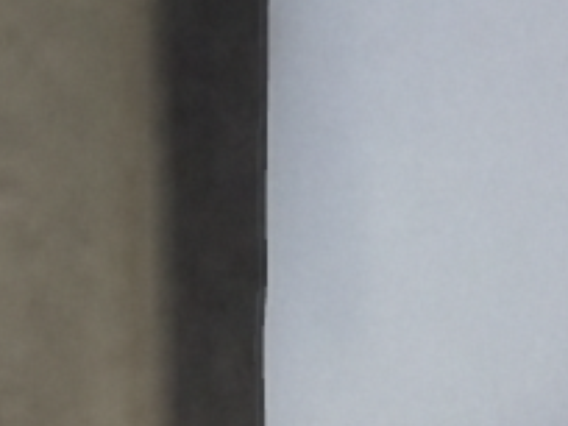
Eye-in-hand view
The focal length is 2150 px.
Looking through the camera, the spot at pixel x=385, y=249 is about 17.4 cm away.
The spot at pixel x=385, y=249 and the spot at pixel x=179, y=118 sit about 2.1 cm from each other.
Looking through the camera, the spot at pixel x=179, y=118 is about 16.4 cm away.
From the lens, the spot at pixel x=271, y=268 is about 17.2 cm away.
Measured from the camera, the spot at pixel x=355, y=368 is 17.4 cm away.
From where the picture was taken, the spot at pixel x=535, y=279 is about 17.7 cm away.
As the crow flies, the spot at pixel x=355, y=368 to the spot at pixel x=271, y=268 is 1.1 cm.
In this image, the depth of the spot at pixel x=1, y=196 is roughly 15.8 cm.
